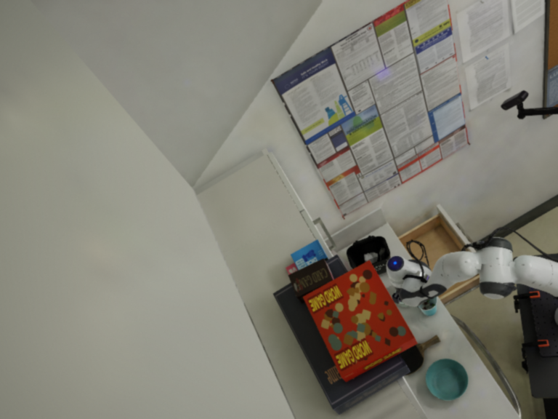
how far the red game box at <360, 306> from the teal bowl at <448, 375>
Report lengths in metres. Roughly is fine.
About 1.1m, straight-line.
What distance is there between the dark game box at <309, 274> and pixel <303, 76> (metres)? Roughly is fine.
It comes to 0.7m.
Looking at this photo, what's the depth of the red game box at <360, 306> (metres)? Roughly is fine.
Roughly 1.7m from the viewpoint.
which of the dark game box at <309, 274> and the teal bowl at <448, 375> does the camera see from farther away
Looks like the teal bowl.
Can you tell how far pixel <303, 76> is from the camera (metres)? Roughly is fine.
Around 2.1m.
If you measured straight from pixel <197, 196> to pixel <256, 110> with a ruler, what would you get (metres)? Roughly is fine.
Around 0.4m.
Need depth of pixel <256, 110> from the camera. Report lengths in metres. Roughly is fine.
The depth is 2.2m.
